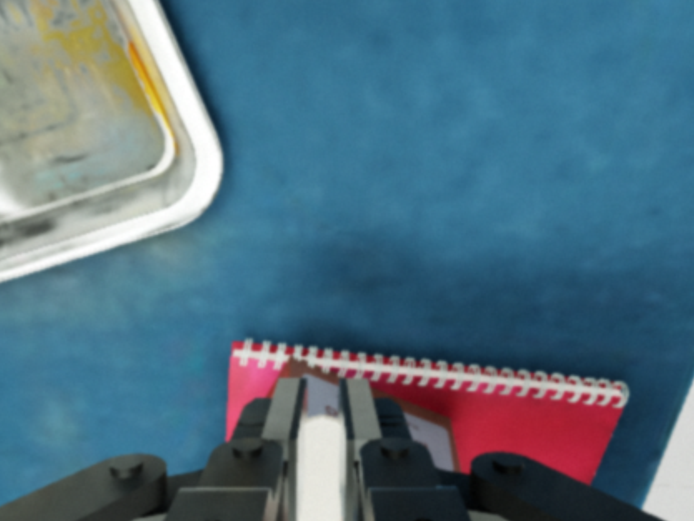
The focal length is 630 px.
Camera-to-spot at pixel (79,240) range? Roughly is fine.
28 cm
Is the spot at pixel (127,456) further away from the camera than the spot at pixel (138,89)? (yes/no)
no
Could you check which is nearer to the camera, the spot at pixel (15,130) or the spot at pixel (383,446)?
the spot at pixel (383,446)
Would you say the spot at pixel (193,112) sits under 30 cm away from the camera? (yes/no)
yes
